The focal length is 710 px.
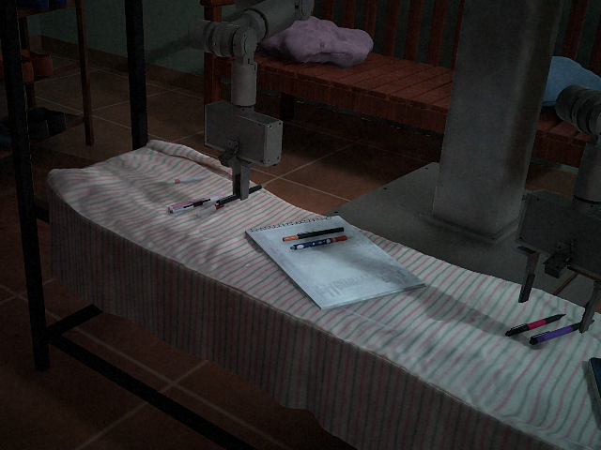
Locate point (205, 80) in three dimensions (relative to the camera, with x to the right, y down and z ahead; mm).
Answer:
(-407, -620, 3041)

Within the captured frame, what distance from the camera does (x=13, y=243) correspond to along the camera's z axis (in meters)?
2.266

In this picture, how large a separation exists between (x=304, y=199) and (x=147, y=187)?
1206 millimetres

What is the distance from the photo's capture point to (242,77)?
1.309m

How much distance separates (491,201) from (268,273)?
525 mm

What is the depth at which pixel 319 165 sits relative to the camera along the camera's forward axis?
3.050 metres

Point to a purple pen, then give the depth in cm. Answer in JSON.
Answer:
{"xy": [562, 331], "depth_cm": 114.2}

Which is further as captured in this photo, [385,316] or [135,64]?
[135,64]

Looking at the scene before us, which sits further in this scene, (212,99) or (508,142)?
(212,99)

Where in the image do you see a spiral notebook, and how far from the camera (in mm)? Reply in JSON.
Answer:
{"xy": [353, 280], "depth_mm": 1253}

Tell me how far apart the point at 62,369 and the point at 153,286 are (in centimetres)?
53.1

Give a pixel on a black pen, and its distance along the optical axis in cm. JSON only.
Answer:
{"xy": [330, 232], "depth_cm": 140.8}

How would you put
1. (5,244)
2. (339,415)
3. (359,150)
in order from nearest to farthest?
(339,415)
(5,244)
(359,150)

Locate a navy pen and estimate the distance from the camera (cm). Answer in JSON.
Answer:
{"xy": [298, 246], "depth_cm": 133.9}

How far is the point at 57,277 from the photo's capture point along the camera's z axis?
152.8 centimetres

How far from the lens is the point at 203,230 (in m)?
1.410

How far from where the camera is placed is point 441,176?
1548 millimetres

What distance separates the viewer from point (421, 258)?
53.59 inches

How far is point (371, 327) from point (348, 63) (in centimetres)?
190.3

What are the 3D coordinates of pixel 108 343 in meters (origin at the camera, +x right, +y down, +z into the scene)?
(-0.491, 0.303, 1.819)

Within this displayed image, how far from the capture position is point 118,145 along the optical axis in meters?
3.118
